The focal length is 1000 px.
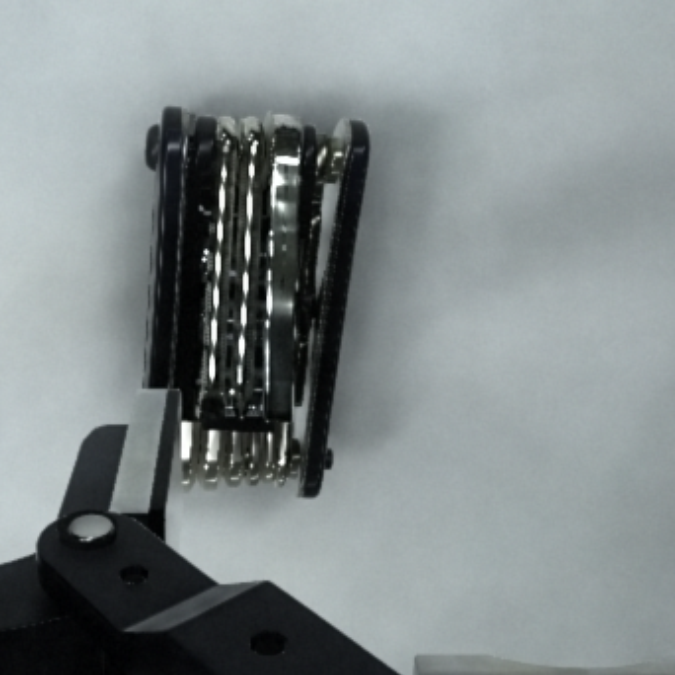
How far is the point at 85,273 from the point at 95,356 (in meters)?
0.021

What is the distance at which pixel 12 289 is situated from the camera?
0.751ft

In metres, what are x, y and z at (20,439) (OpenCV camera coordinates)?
(-0.078, 0.025, 0.243)

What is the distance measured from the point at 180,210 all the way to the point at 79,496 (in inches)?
3.49

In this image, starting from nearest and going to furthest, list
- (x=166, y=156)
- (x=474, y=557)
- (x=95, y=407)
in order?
(x=166, y=156), (x=95, y=407), (x=474, y=557)

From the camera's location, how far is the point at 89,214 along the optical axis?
225 mm

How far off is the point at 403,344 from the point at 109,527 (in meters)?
0.147

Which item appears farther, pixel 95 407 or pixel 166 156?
pixel 95 407

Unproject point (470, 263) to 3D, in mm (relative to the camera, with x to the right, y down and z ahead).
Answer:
(31, -18, 242)

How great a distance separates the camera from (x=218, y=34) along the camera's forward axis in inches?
8.46

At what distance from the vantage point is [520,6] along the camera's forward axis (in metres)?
0.222

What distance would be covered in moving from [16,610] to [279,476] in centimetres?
12.7

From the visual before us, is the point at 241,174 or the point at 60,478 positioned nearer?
the point at 241,174

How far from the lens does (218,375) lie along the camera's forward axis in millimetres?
202

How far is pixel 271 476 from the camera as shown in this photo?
22.9cm

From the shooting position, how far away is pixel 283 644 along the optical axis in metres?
0.088

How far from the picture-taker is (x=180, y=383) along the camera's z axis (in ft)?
0.721

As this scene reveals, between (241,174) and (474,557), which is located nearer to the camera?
(241,174)

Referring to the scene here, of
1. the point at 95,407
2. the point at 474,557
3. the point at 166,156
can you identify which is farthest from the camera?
the point at 474,557

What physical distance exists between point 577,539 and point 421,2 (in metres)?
0.145

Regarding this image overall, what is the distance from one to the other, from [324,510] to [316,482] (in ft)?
0.115

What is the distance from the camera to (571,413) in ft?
0.855

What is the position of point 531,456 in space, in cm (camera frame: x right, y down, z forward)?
(4.9, 3.0, 26.4)
